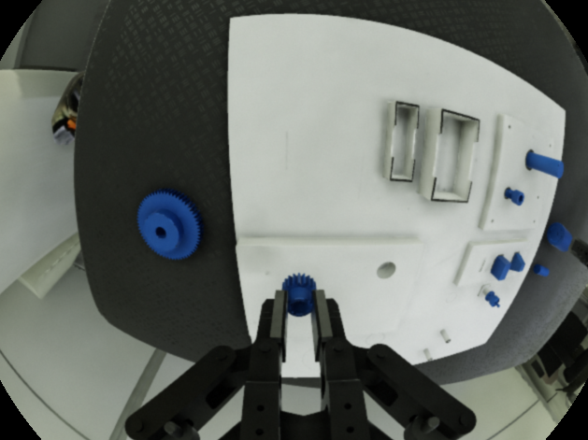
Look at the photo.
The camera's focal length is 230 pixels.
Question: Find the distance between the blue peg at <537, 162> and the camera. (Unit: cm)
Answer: Roughly 12.4 cm from the viewpoint.

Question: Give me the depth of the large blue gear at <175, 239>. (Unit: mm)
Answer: I'd say 162 mm.

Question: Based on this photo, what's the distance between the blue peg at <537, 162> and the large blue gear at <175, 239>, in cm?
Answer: Roughly 32.9 cm in a straight line.

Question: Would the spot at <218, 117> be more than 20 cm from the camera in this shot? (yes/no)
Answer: No

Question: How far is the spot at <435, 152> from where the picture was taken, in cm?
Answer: Somewhere near 13.4 cm.

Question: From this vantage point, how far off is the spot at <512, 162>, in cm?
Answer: Close to 13.9 cm.

